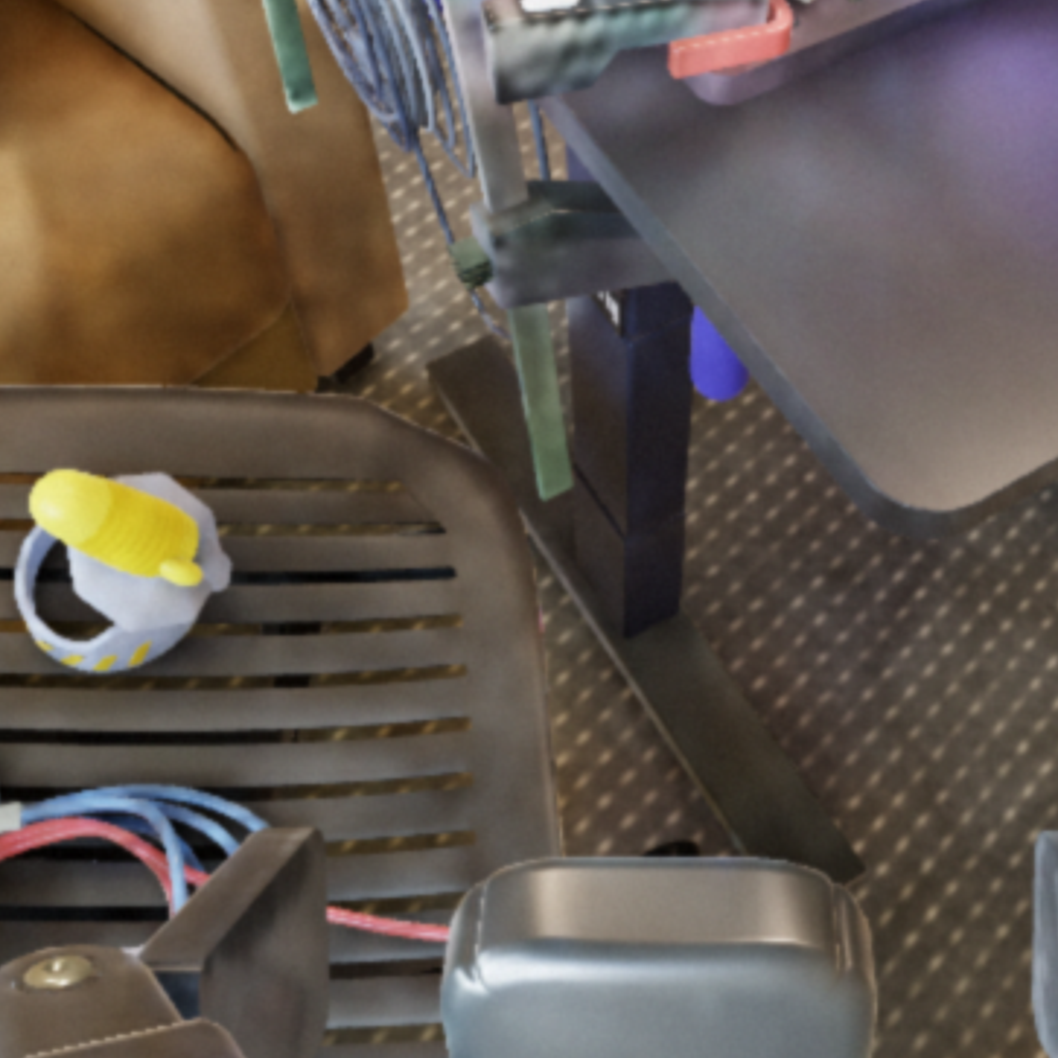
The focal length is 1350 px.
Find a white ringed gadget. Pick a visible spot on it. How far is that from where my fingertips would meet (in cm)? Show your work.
Where the fingertips would meet: at (677, 893), depth ~ 14.7 cm
White ringed gadget: at (164, 561), depth ~ 57.4 cm
Forward = object depth - fingertip depth = 57.4 - 14.7 = 42.7 cm
Right of the fingertips ~ -21.8 cm
Down from the fingertips ~ -1.6 cm
Distance = sqrt(forward**2 + right**2 + down**2) = sqrt(42.7**2 + (-21.8)**2 + (-1.6)**2) = 48.0 cm
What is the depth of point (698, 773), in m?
0.991
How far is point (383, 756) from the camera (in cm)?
60.3
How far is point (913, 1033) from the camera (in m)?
0.952
